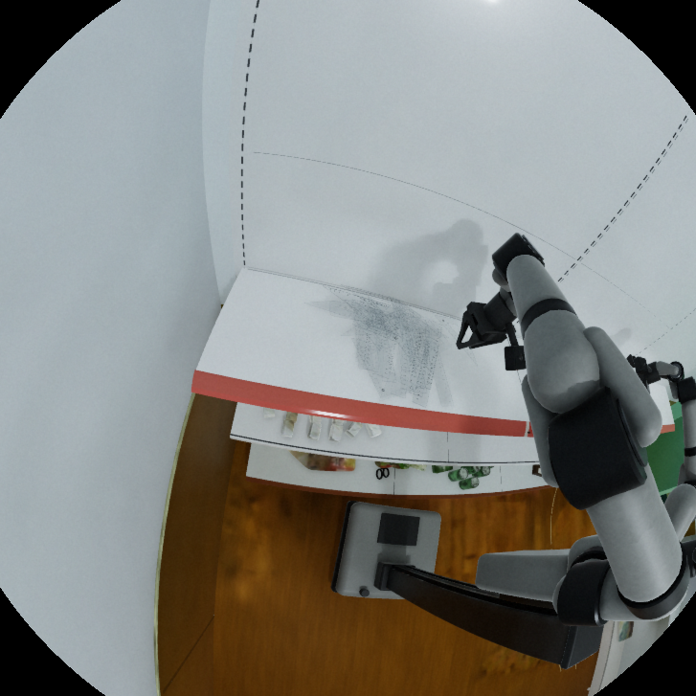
Measured from the camera, the spot at pixel (605, 334) is 16.7cm away.
From the viewpoint of this photo, the translucent speckled sheet at pixel (381, 329) is 57.8cm away.
Relative to the camera, the spot at pixel (345, 467) sits at a depth of 129.4cm.
Of the spot at pixel (510, 579) and the spot at pixel (609, 416), the camera is closer to the spot at pixel (609, 416).
The camera sees the spot at pixel (620, 535) at a depth of 11.7cm.
The z-distance from the camera to the spot at pixel (596, 375) is 16.3cm.
The spot at pixel (560, 397) lies at roughly 17.8cm from the camera.
